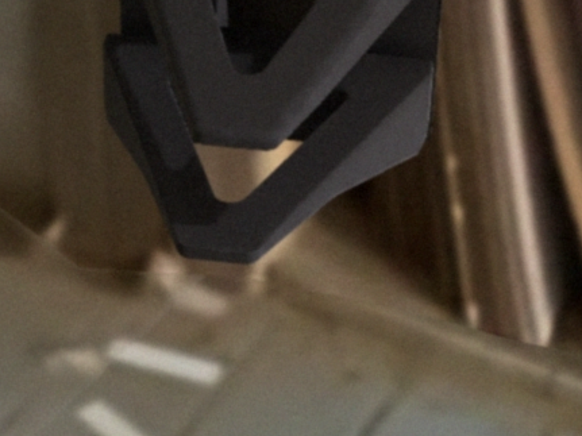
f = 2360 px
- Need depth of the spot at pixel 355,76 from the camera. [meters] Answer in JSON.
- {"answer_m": 0.48}
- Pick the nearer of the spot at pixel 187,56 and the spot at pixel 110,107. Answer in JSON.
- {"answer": "spot at pixel 187,56"}
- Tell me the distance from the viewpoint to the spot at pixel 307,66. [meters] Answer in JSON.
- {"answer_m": 0.42}
